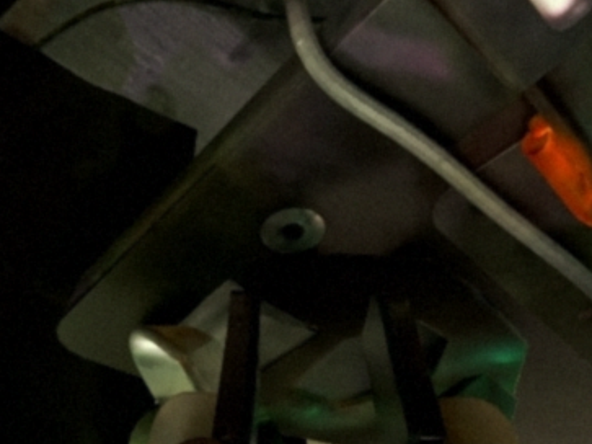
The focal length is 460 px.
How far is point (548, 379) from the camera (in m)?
0.223
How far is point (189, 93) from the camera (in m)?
1.010
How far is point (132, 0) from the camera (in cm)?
85.8
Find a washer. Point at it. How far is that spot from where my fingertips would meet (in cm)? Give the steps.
Where the fingertips would meet: pixel (316, 313), depth ~ 11.4 cm
Washer: pixel (315, 222), depth ~ 13.6 cm
Ahead = object depth - fingertip depth = 13.6 - 11.4 = 2.2 cm
Right of the fingertips ~ 0.2 cm
Down from the fingertips ~ -2.3 cm
Total distance = sqrt(ahead**2 + right**2 + down**2) = sqrt(2.2**2 + 0.2**2 + (-2.3)**2) = 3.2 cm
